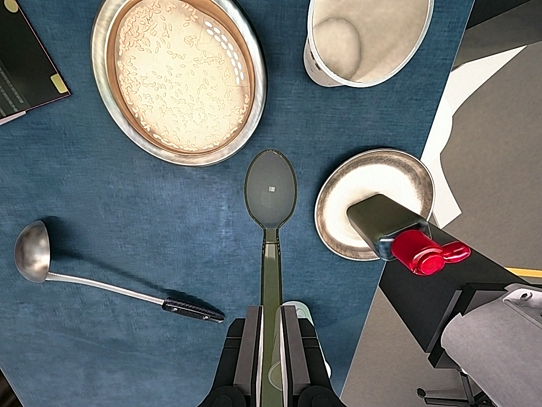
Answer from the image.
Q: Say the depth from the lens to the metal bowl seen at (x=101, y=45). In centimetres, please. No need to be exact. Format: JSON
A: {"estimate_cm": 15}
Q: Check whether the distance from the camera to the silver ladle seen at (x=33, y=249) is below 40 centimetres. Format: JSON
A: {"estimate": true}
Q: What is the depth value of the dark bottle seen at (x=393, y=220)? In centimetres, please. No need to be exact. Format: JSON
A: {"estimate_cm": 19}
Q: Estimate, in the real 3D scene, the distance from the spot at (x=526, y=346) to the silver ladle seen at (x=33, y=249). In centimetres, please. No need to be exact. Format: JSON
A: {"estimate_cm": 57}
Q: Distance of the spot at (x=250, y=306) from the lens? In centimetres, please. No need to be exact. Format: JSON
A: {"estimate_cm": 9}
